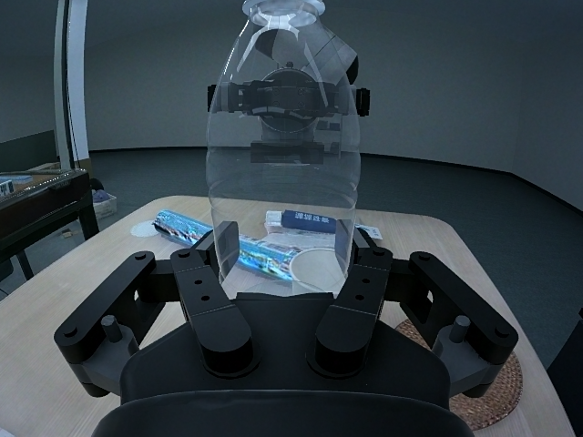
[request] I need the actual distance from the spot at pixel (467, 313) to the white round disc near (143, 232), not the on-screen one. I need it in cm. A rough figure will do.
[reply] 52
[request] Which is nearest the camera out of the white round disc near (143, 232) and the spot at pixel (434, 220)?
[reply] white round disc near (143, 232)
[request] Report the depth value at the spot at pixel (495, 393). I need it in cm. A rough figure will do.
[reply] 18
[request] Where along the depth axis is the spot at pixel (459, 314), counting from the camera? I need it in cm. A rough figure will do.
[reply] 7
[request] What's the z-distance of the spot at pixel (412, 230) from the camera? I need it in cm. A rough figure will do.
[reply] 52
